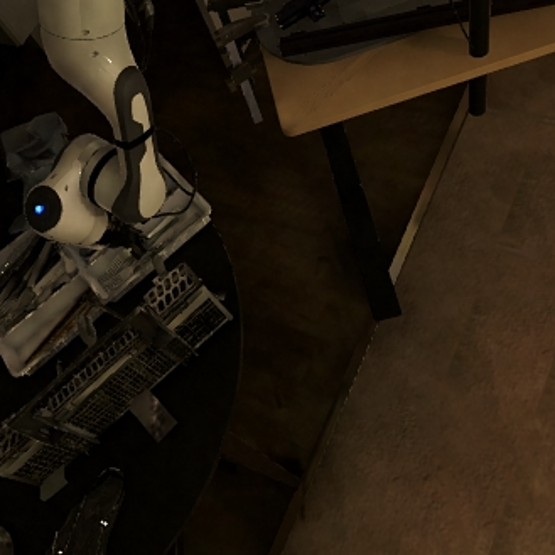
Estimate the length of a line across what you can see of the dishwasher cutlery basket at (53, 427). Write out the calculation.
Real span: about 45.1 cm
Edges: (5, 477), (207, 286)
Apparent span = sqrt((207 - 5)^2 + (477 - 286)^2) = 278 px
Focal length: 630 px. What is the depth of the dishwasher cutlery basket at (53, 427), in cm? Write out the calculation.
Depth = focal length * real span / apparent span = 630 * 45.1 / 278 = 102.2 cm
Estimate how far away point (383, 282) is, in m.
1.84
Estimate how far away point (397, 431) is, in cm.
165.4
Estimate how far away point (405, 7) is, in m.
1.08
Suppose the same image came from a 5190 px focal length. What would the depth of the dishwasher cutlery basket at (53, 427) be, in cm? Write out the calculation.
Depth = focal length * real span / apparent span = 5190 * 45.1 / 278 = 842.0 cm
